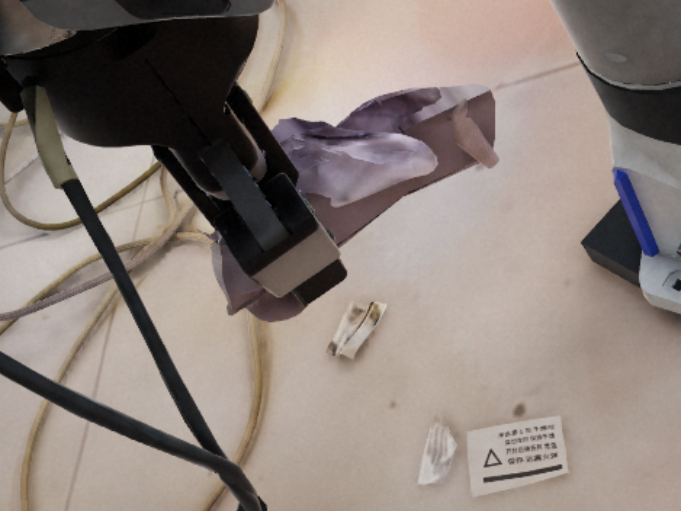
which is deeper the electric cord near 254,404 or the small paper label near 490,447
The electric cord

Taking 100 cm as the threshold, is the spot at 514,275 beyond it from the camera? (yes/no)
No

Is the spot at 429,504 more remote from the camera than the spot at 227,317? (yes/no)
No

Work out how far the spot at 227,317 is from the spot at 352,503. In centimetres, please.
19.4 cm

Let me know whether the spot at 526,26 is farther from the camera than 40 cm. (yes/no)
Yes

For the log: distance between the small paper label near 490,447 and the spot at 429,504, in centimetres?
4.5 cm

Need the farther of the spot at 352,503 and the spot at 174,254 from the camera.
The spot at 174,254

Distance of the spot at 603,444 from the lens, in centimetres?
67.4 cm

